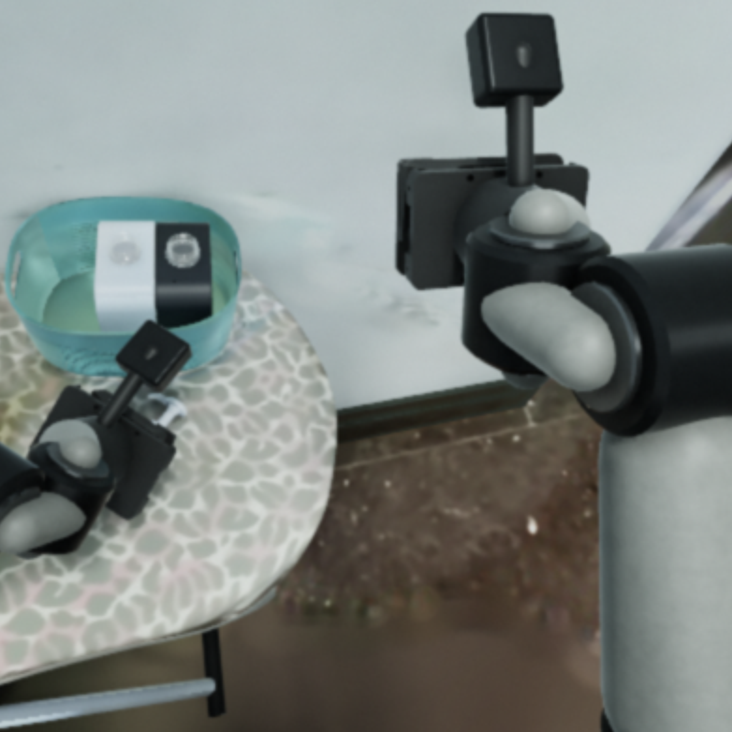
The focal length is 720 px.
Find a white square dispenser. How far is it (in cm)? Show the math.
Location: (120, 289)
Endpoints: (95, 276), (154, 275)
Size in pixels = √((154 − 95)² + (276 − 275)²) = 59 px
True size ≈ 5.0 cm
Distance = focal length × true size ÷ size in pixels = 720 × 5.0 ÷ 59 = 61.0 cm
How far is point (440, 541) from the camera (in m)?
1.333
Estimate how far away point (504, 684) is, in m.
1.221
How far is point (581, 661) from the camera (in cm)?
126.3
